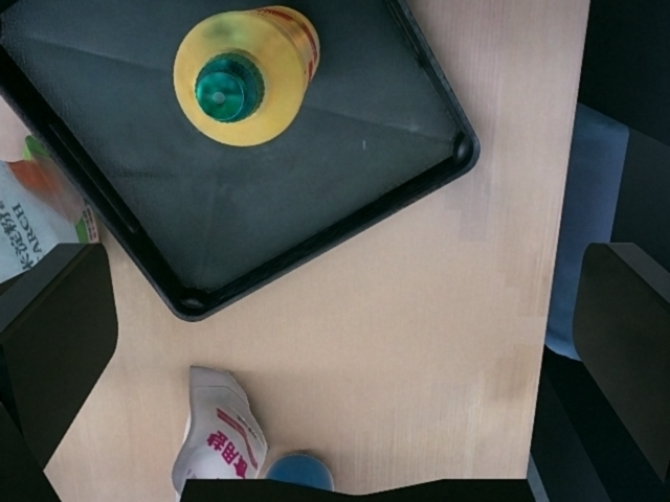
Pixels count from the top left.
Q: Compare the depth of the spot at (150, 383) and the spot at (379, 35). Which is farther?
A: spot at (150, 383)
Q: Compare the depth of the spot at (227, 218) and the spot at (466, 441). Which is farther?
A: spot at (466, 441)
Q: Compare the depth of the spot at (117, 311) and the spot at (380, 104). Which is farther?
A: spot at (117, 311)
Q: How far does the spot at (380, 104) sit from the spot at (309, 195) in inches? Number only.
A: 3.6
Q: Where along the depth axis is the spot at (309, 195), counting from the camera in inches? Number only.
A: 20.1
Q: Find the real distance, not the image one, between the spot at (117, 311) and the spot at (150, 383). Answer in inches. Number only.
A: 3.1
